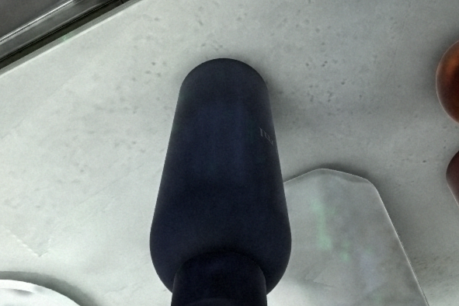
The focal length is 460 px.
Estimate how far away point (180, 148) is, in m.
0.257
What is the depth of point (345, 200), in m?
0.362
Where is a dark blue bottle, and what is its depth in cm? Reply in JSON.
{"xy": [232, 148], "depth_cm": 24.3}
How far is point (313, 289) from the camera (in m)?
0.302
